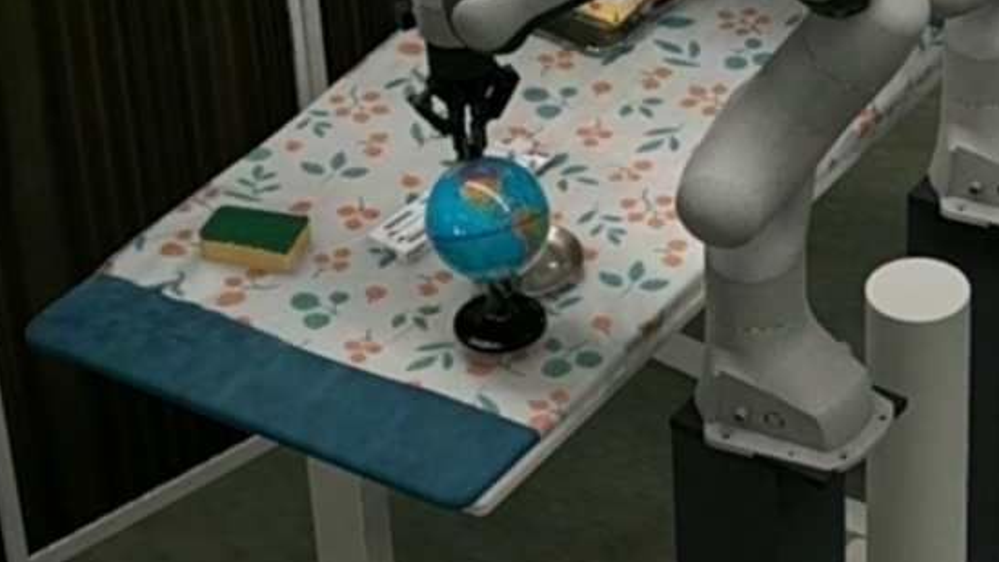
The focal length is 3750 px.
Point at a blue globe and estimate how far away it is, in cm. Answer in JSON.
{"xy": [497, 210], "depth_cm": 412.5}
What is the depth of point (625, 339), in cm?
428.5
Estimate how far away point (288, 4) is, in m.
4.85
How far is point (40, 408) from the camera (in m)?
4.88
